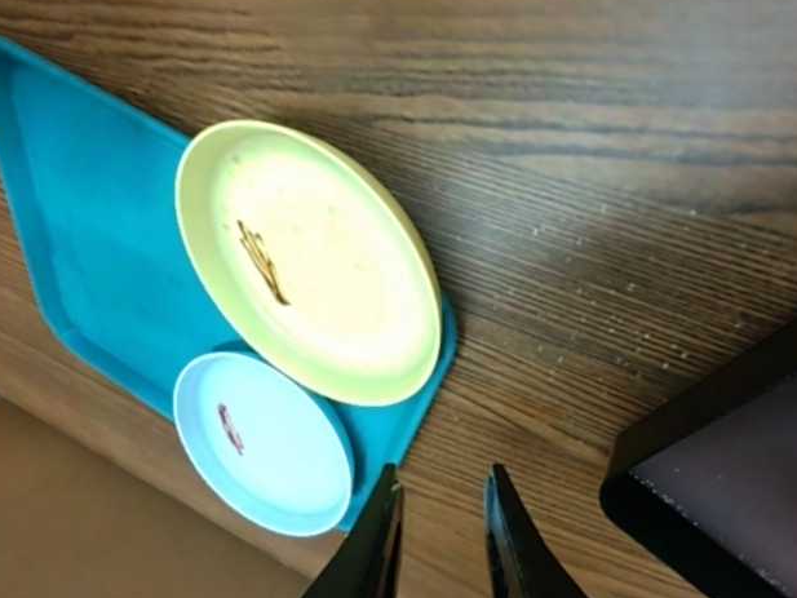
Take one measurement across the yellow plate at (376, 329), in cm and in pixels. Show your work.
Real size ≈ 18.3 cm
Edge pixels: (192, 140), (428, 377)
Size in the image = √((428 − 192)² + (377 − 140)²) = 334 px
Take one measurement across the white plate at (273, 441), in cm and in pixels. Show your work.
Real size ≈ 18.5 cm
Edge pixels: (175, 385), (350, 498)
Size in the image = √((350 − 175)² + (498 − 385)²) = 208 px
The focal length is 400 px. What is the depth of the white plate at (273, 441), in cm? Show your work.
Depth = focal length × real size / size in the image = 400 × 18.5 / 208 = 35.6 cm
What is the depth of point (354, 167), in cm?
17.8
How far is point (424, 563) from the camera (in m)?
0.386
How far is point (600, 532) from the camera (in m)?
0.281
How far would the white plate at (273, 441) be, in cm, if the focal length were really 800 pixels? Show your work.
Depth = focal length × real size / size in the image = 800 × 18.5 / 208 = 71.2 cm
